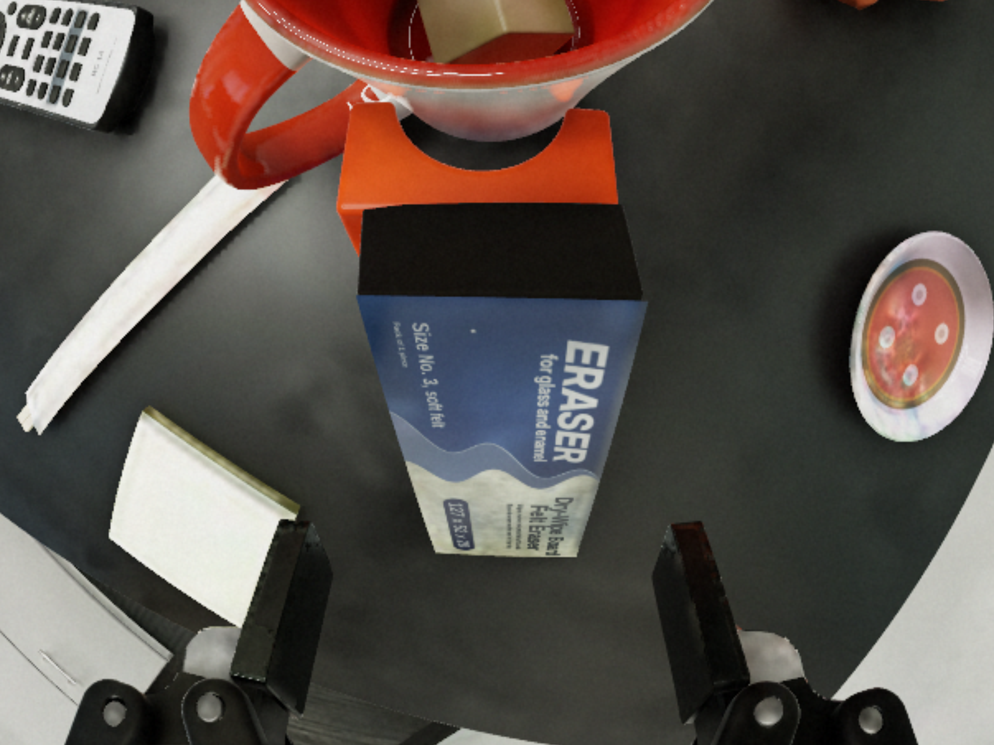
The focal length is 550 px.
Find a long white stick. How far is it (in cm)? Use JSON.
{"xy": [48, 396], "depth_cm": 18.7}
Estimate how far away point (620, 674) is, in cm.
22.2
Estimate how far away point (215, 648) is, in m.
0.08
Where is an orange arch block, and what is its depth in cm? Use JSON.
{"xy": [549, 178], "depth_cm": 11.4}
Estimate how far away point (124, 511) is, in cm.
19.5
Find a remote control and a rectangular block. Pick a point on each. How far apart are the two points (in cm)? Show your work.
Remote control: at (14, 53), depth ≈ 14.5 cm
Rectangular block: at (539, 402), depth ≈ 11.1 cm
Gap in the image plane ≈ 25.2 cm
Depth gap = 14.5 − 11.1 = 3.4 cm
Straight-line distance = √(gap in the image plane² + depth gap²) = √(25.2² + 3.4²) = 25.4 cm
